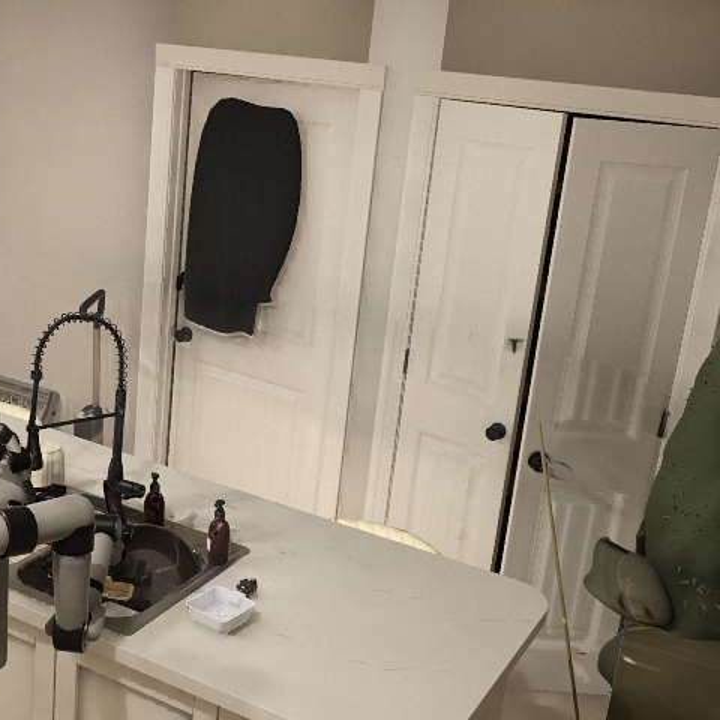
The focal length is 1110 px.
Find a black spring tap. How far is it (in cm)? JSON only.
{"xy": [137, 518], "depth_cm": 302.8}
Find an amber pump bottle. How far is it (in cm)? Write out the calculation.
Position in the image: (215, 557)
Endpoints: (219, 520), (219, 565)
Apparent size = 565 - 520 = 45 px
Actual size ~ 11.7 cm
Depth = focal length * actual size / apparent size = 1110 * 11.7 / 45 = 288.6 cm
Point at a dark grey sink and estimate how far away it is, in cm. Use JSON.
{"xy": [198, 546], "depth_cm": 292.1}
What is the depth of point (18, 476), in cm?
270.1
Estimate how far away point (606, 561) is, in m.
3.346
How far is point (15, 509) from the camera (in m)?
2.139
